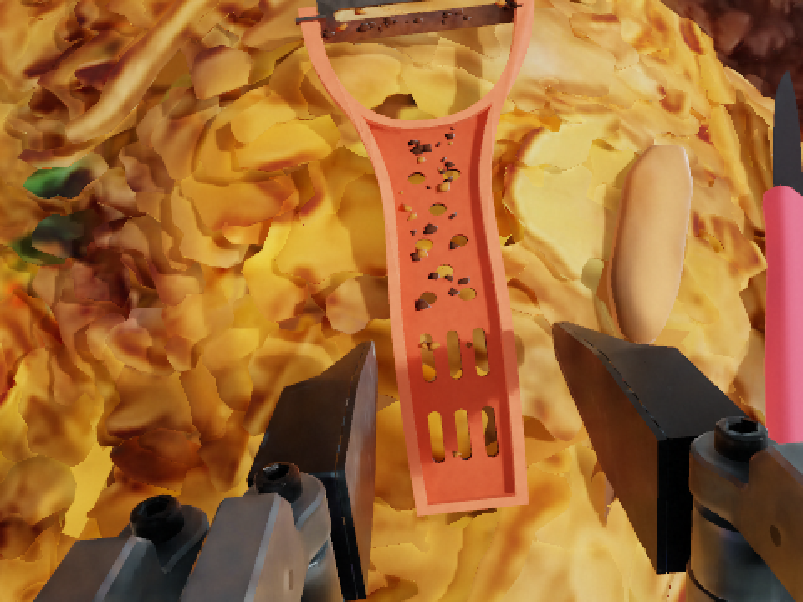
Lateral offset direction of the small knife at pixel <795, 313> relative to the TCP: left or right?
Should be right.
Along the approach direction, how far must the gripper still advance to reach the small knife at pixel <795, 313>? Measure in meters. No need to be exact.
0.03 m ahead.
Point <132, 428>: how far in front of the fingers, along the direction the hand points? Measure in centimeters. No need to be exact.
It's 3 cm.
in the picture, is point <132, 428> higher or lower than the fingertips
In the picture, point <132, 428> appears lower than the fingertips.
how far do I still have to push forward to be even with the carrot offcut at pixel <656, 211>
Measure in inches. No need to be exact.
Still 1 in.
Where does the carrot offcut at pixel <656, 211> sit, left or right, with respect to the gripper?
My answer: right.
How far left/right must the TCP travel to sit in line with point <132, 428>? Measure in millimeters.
92 mm left or so.
